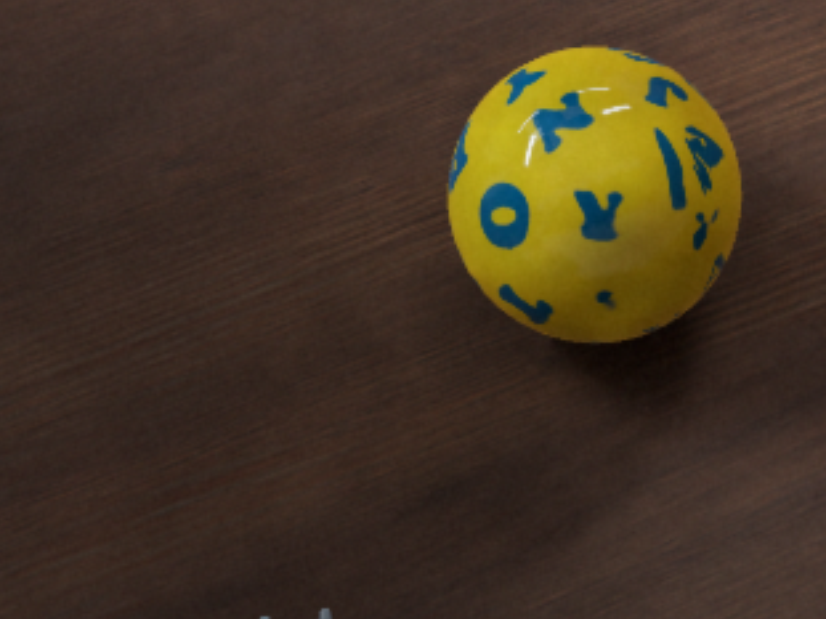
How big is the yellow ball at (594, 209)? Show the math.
True span ≈ 6.4 cm
Endpoints: (594, 48), (594, 342)
Span in the image = 342 - 48 = 294 px
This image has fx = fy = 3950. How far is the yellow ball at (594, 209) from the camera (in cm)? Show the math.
Distance from the camera = focal length · true span / span in the image = 3950 · 6.4 / 294 = 86.0 cm
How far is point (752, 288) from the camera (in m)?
0.900
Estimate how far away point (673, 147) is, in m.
0.854
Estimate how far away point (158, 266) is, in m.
0.908
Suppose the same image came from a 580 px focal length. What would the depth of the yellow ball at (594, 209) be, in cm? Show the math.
Distance from the camera = focal length · true span / span in the image = 580 · 6.4 / 294 = 12.6 cm
